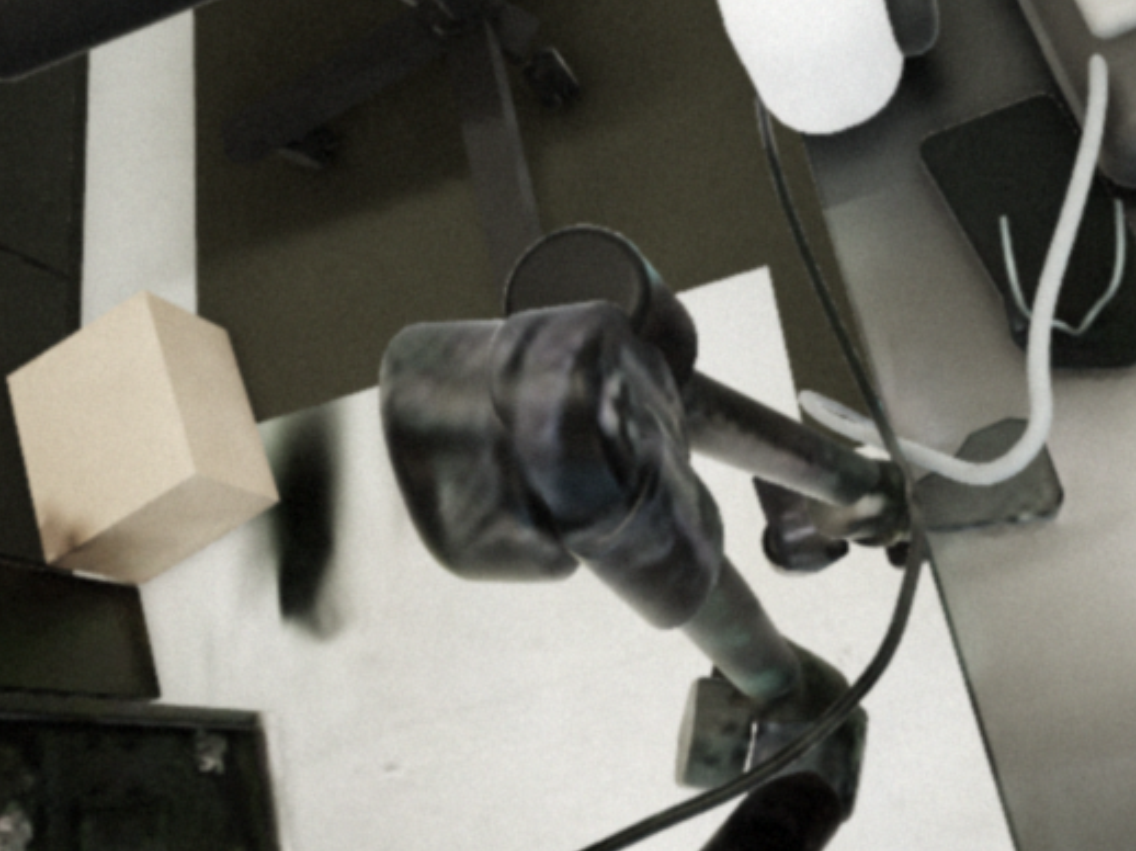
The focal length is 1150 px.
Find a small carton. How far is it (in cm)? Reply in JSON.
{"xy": [165, 428], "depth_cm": 118.7}
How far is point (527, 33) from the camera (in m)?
1.275
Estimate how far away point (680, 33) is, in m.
1.314
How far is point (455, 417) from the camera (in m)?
0.161
